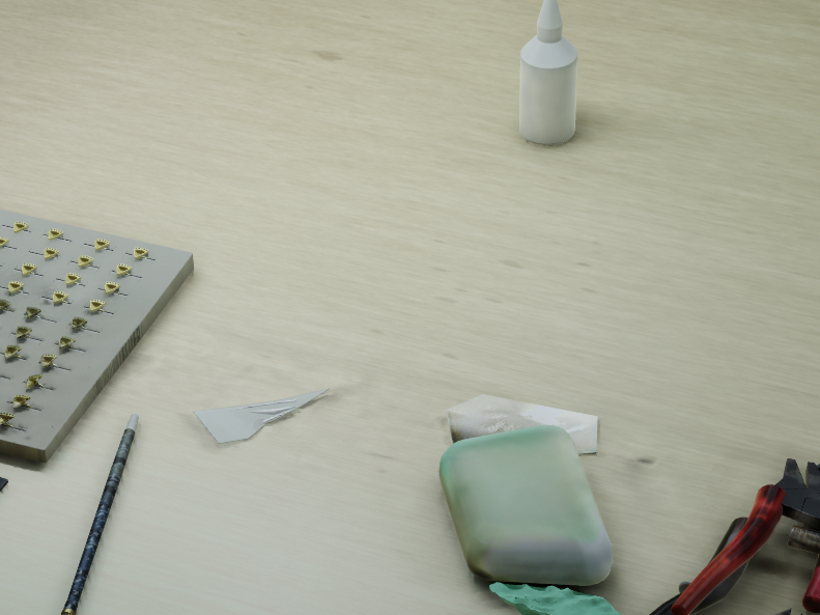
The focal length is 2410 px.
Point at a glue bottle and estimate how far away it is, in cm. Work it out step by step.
Position in the image: (545, 77)
Edge pixels: (520, 65), (577, 67)
Size in pixels = sqrt((577 - 520)^2 + (67 - 65)^2) = 57 px
Physical size ≈ 3.5 cm
Distance = focal length * physical size / size in pixels = 2410 * 3.5 / 57 = 148.0 cm
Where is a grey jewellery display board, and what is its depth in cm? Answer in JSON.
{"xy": [139, 292], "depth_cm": 142.3}
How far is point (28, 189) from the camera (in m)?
1.53
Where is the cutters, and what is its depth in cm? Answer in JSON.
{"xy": [766, 507], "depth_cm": 123.6}
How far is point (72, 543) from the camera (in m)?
1.28
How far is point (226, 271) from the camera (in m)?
1.46
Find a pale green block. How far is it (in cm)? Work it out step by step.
Position in the image: (543, 532)
Edge pixels: (457, 535), (591, 491)
Size in pixels = sqrt((591 - 457)^2 + (535 - 491)^2) = 141 px
Physical size ≈ 7.4 cm
Distance = focal length * physical size / size in pixels = 2410 * 7.4 / 141 = 126.5 cm
